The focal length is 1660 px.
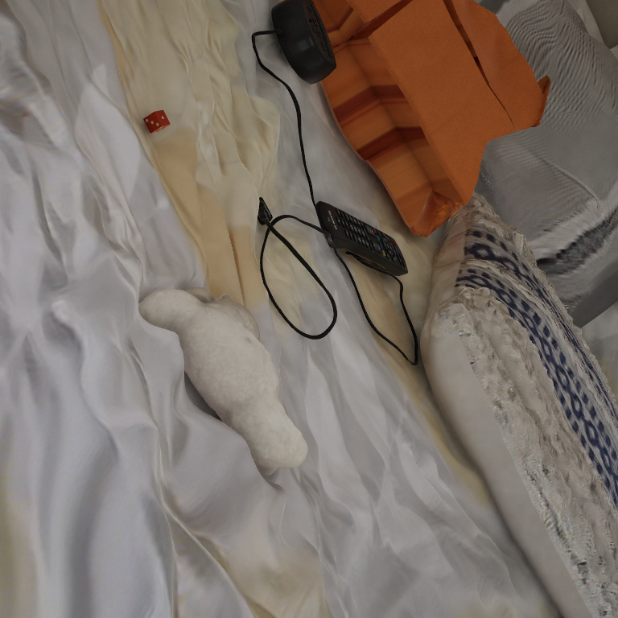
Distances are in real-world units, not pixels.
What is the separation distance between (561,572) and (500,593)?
0.123 m

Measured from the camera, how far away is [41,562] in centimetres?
104.1

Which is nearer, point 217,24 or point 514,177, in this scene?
point 217,24

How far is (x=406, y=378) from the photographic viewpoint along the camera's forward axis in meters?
1.905

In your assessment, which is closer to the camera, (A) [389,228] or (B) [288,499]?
(B) [288,499]

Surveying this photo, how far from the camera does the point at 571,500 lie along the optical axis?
1.955m

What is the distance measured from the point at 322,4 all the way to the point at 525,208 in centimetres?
56.1

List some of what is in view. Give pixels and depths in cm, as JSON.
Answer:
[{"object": "red die", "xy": [154, 121], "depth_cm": 149.8}, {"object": "black cord", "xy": [264, 219], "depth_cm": 164.5}, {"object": "alarm clock", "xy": [318, 57], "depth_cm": 191.4}]

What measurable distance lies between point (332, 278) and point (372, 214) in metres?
0.215

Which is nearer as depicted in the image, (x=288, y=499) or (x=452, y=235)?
(x=288, y=499)

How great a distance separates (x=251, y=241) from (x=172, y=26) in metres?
0.227

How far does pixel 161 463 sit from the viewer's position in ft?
4.034

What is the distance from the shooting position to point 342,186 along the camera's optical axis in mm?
1956

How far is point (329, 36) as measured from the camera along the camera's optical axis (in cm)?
202.3

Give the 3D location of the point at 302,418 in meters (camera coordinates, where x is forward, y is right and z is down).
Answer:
(1.582, -0.006, 0.105)

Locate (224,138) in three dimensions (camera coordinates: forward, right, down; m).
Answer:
(1.657, -0.084, -0.171)

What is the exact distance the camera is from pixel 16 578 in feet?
3.298

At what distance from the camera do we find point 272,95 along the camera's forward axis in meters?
1.799
